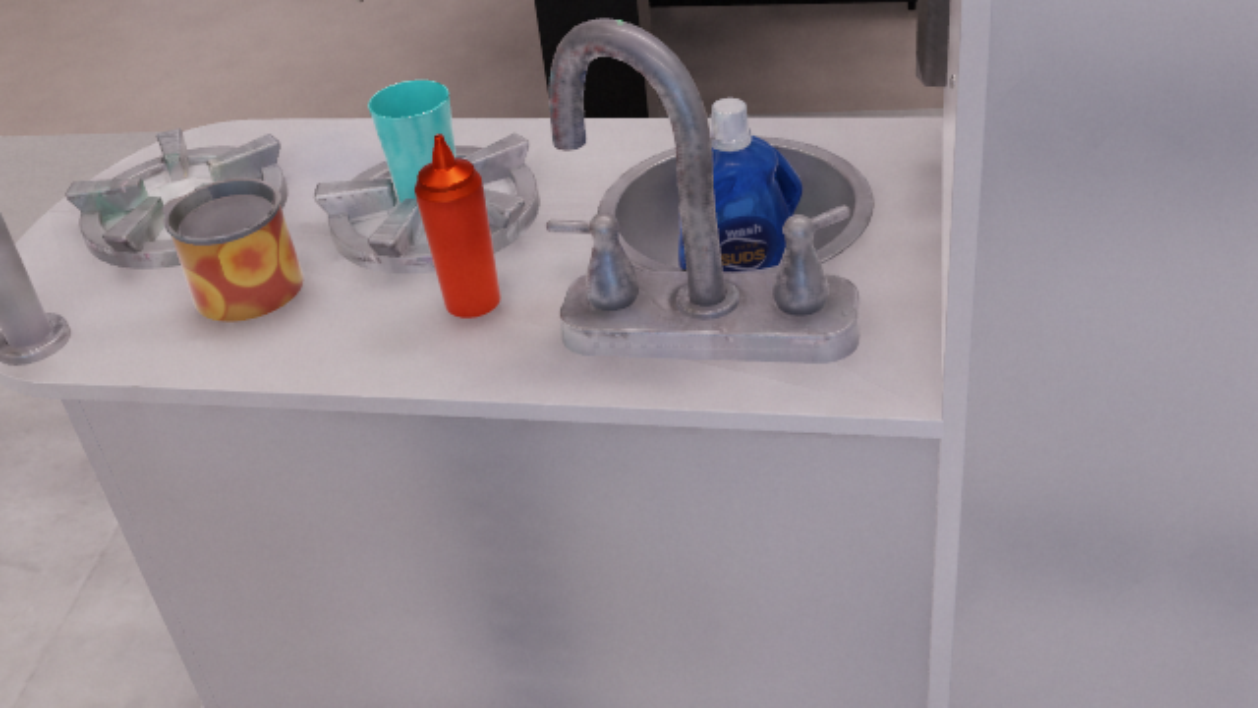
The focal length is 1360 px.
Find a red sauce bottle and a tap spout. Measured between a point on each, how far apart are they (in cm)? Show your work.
Red sauce bottle: pixel (464, 242), depth: about 72.5 cm
Tap spout: pixel (571, 52), depth: about 67.1 cm
Gap across the image: about 10.7 cm
Depth gap = 72.5 - 67.1 = 5.4 cm
Straight-line distance = sqrt(gap across the image^2 + depth gap^2) = sqrt(10.7^2 + 5.4^2) = 12.0 cm
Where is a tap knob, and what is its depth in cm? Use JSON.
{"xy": [606, 260], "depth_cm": 70.8}
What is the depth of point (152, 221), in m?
0.84
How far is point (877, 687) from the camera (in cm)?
79.4
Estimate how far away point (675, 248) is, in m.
0.88
